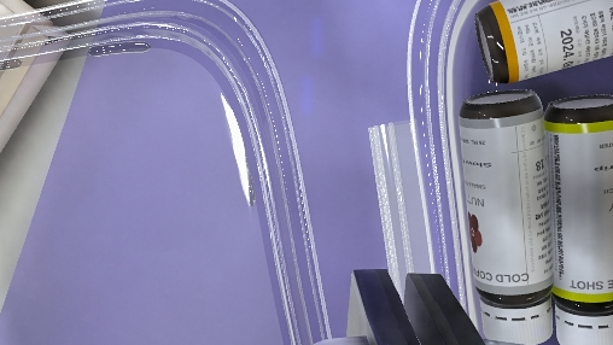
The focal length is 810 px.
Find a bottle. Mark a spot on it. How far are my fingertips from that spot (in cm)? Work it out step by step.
Where the fingertips would meet: at (391, 316), depth ≈ 16.9 cm
Bottle: at (496, 156), depth ≈ 23.7 cm
Ahead = object depth − fingertip depth = 23.7 − 16.9 = 6.8 cm
Right of the fingertips ≈ 4.4 cm
Down from the fingertips ≈ -3.8 cm
Total distance = √(ahead² + right² + down²) = √(6.8² + 4.4² + (-3.8)²) = 8.9 cm
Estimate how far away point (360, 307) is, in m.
0.153
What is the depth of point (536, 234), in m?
0.243
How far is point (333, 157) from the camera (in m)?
0.271
